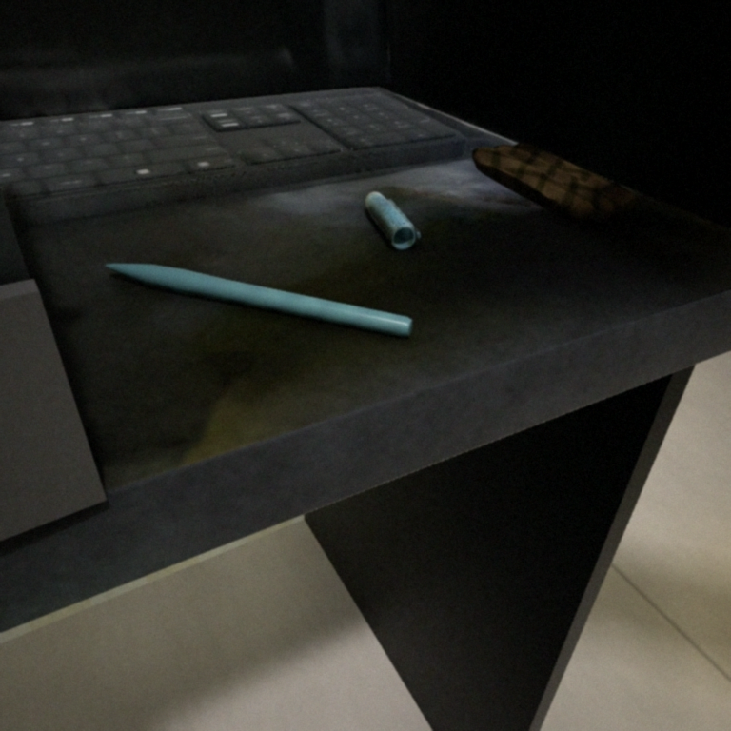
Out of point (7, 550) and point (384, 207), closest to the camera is point (7, 550).
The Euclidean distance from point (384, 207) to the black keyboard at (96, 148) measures 17.3 centimeters.
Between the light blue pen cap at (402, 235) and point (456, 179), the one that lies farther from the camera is point (456, 179).
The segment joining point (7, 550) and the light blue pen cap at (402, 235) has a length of 20.7 centimeters.
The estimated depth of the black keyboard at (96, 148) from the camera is 34.4 centimeters.
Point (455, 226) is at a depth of 31.1 centimeters.
